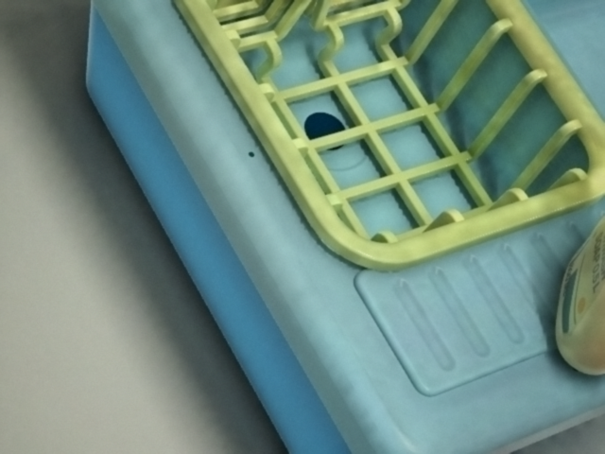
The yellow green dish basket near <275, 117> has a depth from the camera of 71 cm.
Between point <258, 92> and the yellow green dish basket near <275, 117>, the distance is 1 cm.
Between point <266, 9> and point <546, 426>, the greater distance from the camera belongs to point <266, 9>.
